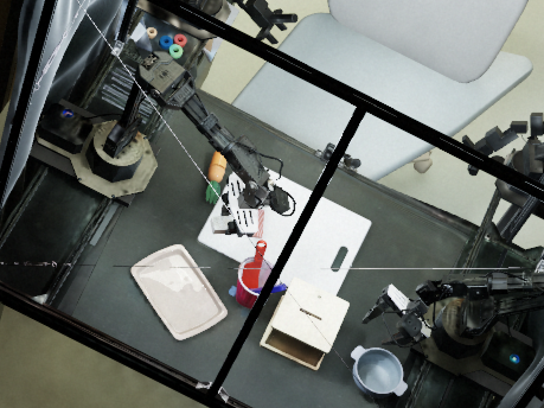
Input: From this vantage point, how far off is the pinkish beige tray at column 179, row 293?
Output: 4.49 metres
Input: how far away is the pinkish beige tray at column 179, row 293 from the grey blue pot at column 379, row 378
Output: 0.52 metres
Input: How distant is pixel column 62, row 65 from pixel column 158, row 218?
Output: 0.44 metres
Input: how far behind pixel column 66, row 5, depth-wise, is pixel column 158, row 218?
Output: 0.77 metres
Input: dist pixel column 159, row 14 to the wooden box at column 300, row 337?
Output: 0.98 metres
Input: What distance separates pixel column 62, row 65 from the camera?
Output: 4.46 metres
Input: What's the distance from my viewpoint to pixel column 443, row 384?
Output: 4.54 metres
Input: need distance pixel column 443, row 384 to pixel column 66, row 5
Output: 1.39 metres
